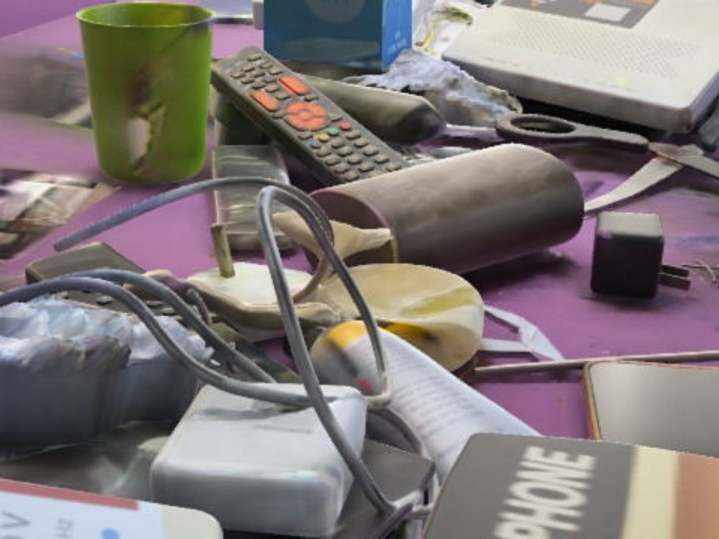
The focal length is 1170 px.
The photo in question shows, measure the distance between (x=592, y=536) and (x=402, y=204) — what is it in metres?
0.325

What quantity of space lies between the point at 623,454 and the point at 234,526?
114 mm

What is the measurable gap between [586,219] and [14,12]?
614 millimetres

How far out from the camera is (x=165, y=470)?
0.290 m

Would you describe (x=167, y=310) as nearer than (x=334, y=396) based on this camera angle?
No

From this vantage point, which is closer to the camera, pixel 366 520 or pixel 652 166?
pixel 366 520

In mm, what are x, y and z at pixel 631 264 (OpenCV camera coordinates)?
(120, -2, 519)

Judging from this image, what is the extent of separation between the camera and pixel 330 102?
2.220ft

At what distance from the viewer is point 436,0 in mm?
923

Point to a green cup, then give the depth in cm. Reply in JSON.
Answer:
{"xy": [168, 99], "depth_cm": 62.8}

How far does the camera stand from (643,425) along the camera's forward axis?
40.0 centimetres

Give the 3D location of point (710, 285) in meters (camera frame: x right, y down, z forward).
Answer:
(0.162, 0.007, 0.547)

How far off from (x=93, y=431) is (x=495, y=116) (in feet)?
1.493

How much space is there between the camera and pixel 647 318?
1.672 ft

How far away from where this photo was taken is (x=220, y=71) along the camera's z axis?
69.6cm

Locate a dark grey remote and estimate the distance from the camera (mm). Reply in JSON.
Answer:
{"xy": [274, 105], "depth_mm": 667}

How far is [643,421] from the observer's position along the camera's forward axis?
40.3cm

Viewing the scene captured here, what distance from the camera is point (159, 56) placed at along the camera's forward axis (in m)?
0.616

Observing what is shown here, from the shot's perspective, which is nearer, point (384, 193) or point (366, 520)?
point (366, 520)
